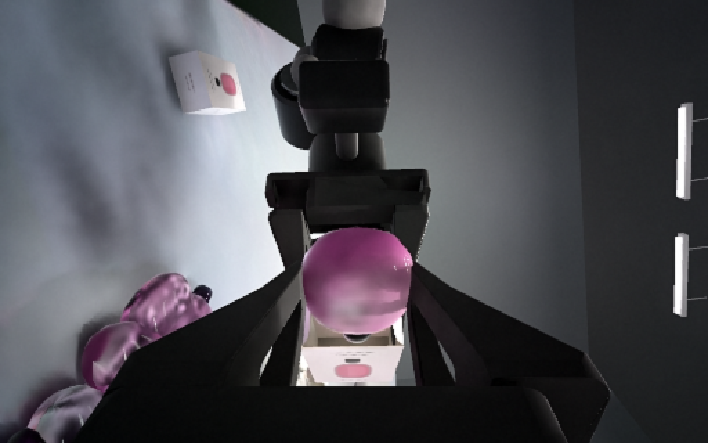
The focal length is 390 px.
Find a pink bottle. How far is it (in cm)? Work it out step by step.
Location: (374, 287)
Edge pixels: (303, 276), (410, 285)
Size in the image = sqrt((410 - 303)**2 + (285 - 276)**2) = 107 px
True size ~ 3.5 cm
Depth = focal length * true size / size in the image = 390 * 3.5 / 107 = 12.8 cm
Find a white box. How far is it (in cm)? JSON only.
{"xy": [208, 85], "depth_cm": 34.2}
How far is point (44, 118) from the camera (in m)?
0.211
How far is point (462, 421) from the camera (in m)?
0.057
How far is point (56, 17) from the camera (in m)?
0.228
